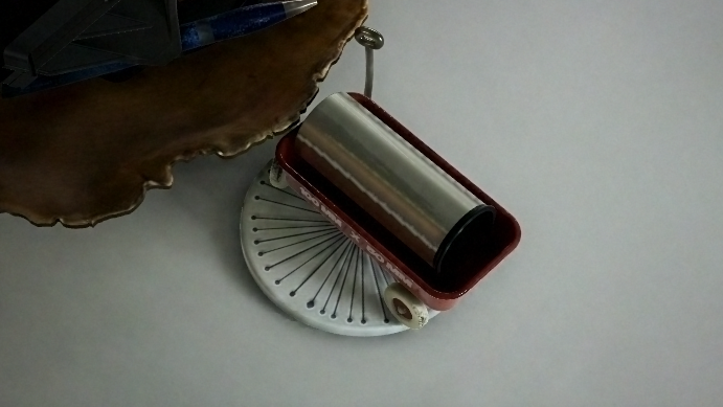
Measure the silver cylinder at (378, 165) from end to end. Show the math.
Real size ≈ 8.7 cm
Edge pixels: (313, 108), (475, 250)
Size in pixels = sqrt((475 - 313)^2 + (250 - 108)^2) = 215 px
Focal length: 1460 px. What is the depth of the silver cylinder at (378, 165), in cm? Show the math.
Depth = focal length * real size / size in pixels = 1460 * 8.7 / 215 = 59.1 cm
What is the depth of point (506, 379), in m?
0.601
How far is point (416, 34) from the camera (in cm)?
70.2
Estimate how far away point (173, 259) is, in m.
0.620
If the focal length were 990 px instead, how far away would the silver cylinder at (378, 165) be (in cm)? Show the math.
Depth = focal length * real size / size in pixels = 990 * 8.7 / 215 = 40.1 cm
